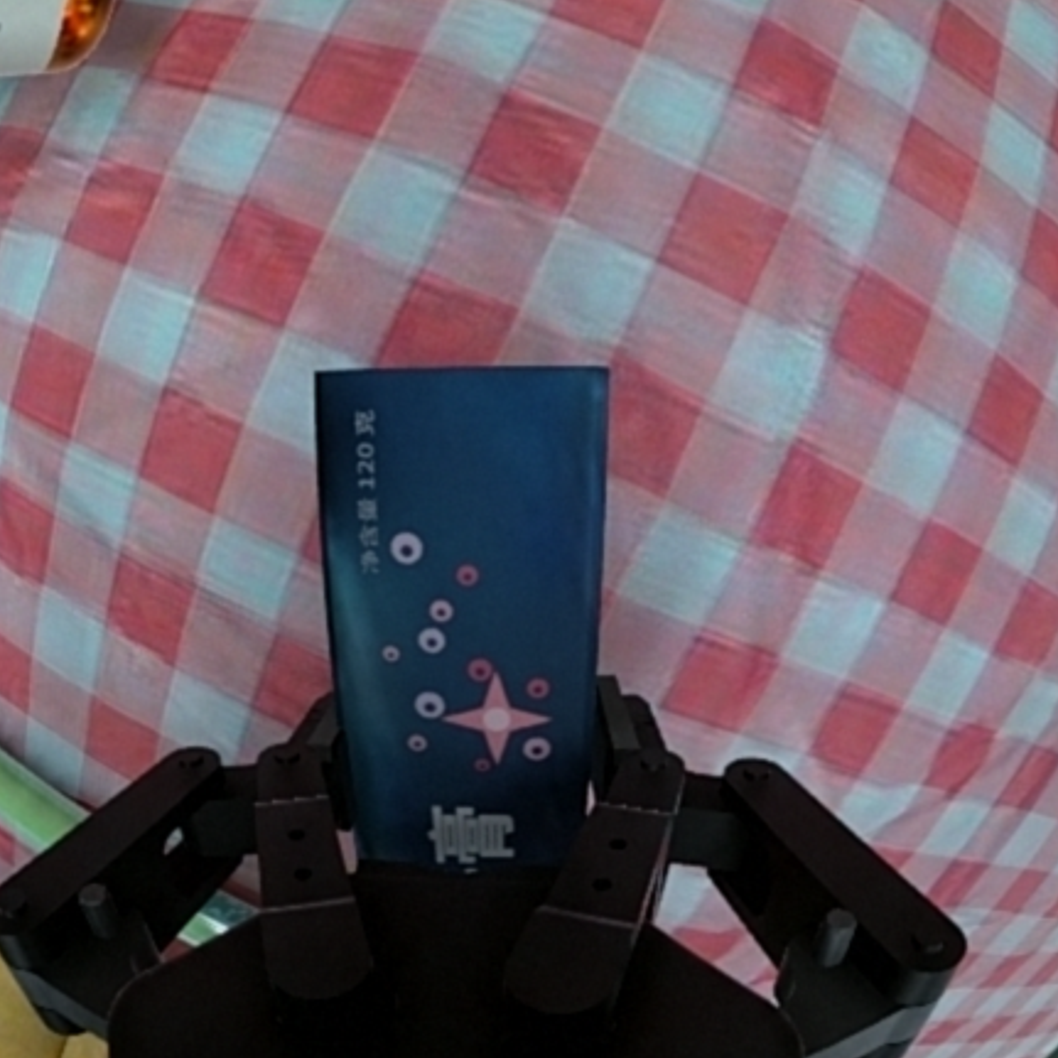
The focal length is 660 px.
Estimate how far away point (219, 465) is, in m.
0.188
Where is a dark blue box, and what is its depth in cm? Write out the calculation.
Position in the image: (462, 462)
Endpoints: (326, 619), (600, 619)
Span in the image = 600 - 326 = 274 px
Actual span ≈ 5.2 cm
Depth = focal length · actual span / span in the image = 660 · 5.2 / 274 = 12.5 cm
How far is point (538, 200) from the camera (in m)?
0.176
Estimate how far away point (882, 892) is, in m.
0.069
